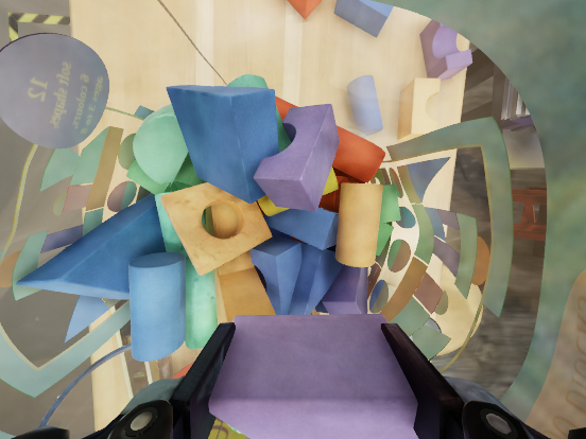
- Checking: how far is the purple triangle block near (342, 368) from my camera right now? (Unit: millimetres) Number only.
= 74
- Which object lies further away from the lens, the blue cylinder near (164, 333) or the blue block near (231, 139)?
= blue cylinder
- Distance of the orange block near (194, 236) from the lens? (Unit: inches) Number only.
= 6.7
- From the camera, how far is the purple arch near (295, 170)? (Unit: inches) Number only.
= 5.0
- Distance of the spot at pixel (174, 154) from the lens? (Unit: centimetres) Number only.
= 17.6
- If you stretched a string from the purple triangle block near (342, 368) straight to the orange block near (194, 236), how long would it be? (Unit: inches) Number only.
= 5.7
